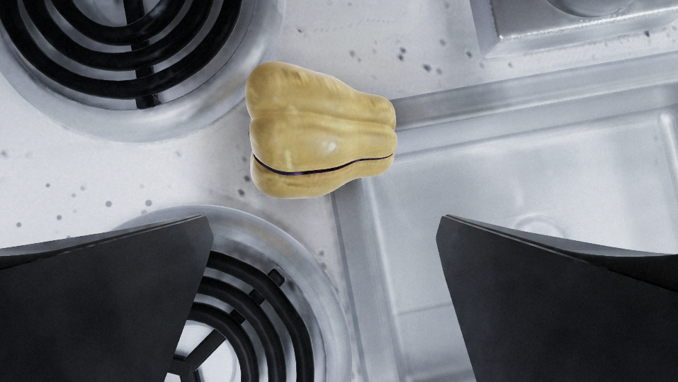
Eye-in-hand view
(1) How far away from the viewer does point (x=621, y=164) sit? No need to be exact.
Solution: about 0.25 metres
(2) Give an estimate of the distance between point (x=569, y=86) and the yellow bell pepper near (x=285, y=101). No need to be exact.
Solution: about 0.13 metres
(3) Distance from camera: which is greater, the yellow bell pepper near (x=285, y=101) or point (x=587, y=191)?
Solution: point (x=587, y=191)
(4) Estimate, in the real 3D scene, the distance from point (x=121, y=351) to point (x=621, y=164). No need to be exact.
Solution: about 0.29 metres
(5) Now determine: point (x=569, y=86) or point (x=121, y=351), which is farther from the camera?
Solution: point (x=569, y=86)
